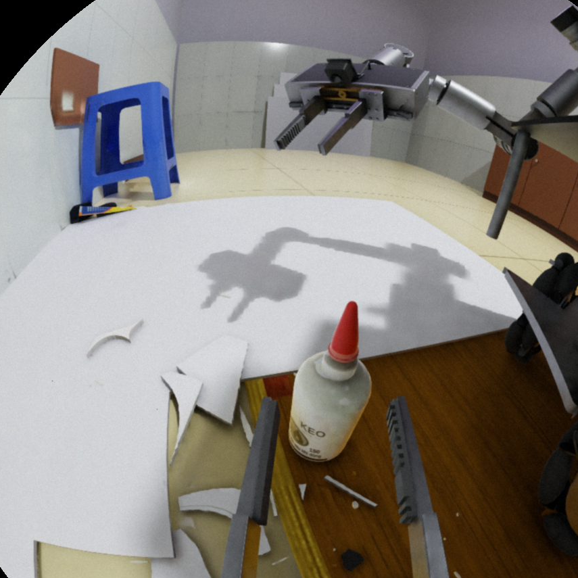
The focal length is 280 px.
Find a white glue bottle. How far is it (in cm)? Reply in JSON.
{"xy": [311, 412], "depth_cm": 17.2}
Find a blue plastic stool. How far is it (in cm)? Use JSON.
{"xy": [110, 106], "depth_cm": 63.6}
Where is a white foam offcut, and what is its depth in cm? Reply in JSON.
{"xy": [218, 399], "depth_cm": 24.8}
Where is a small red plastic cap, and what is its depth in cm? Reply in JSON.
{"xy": [345, 332], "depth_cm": 15.0}
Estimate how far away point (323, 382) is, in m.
0.17
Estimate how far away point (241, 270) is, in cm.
45.0
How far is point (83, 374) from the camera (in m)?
0.24
